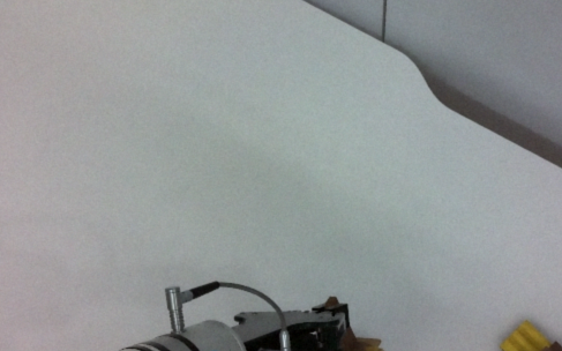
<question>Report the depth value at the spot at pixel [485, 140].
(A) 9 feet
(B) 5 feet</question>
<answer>B</answer>
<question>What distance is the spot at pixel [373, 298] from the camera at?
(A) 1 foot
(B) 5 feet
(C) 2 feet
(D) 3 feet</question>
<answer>B</answer>
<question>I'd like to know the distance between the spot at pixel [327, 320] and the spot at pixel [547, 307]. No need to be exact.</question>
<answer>1 foot</answer>
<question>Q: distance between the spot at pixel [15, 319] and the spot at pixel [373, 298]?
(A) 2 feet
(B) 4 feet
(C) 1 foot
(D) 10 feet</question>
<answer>C</answer>
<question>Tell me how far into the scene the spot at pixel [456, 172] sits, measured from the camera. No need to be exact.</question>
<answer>5 feet</answer>
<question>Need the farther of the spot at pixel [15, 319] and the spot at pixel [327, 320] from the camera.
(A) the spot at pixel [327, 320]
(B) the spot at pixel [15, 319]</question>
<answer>B</answer>
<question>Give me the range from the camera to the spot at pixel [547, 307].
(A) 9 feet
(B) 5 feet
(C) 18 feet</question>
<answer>B</answer>
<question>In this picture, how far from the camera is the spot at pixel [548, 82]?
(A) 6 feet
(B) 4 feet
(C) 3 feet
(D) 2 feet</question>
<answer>B</answer>
